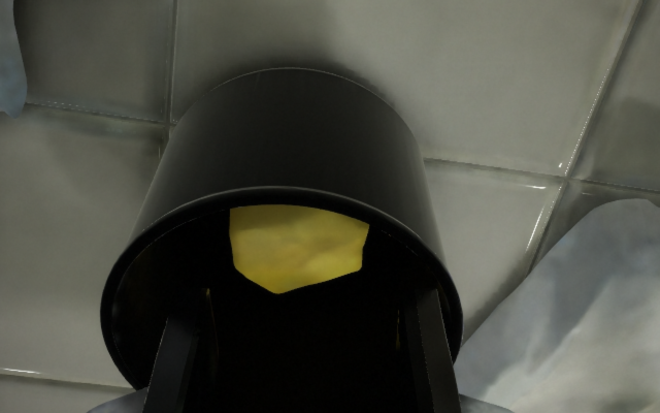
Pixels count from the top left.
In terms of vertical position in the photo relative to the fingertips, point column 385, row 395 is further down.
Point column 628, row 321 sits 110 millimetres from the gripper's fingertips.
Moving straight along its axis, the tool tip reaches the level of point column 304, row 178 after 8 millimetres.
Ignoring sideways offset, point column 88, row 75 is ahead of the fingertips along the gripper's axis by 64 millimetres.
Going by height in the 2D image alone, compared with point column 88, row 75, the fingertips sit lower.
